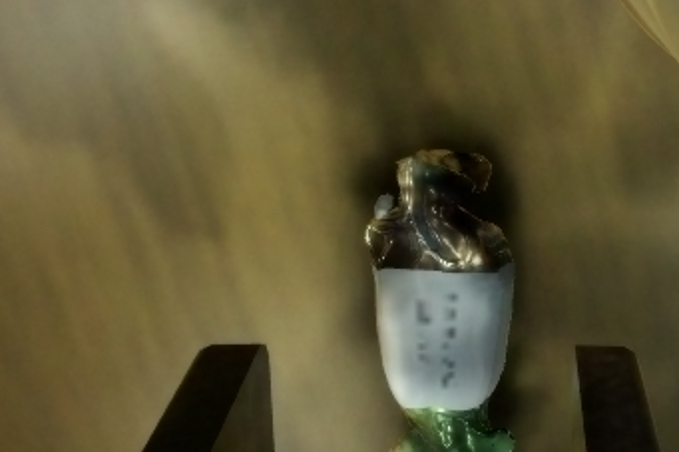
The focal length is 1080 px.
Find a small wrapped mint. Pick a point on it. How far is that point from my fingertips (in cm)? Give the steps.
Where the fingertips would meet: pixel (417, 414), depth ≈ 12.6 cm
Small wrapped mint: pixel (468, 273), depth ≈ 14.8 cm
Forward = object depth − fingertip depth = 14.8 − 12.6 = 2.2 cm
Right of the fingertips ≈ 0.5 cm
Down from the fingertips ≈ -1.3 cm
Straight-line distance = √(forward² + right² + down²) = √(2.2² + 0.5² + (-1.3)²) = 2.6 cm
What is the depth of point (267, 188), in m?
0.16
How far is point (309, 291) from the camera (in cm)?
16.2
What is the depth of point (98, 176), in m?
0.16
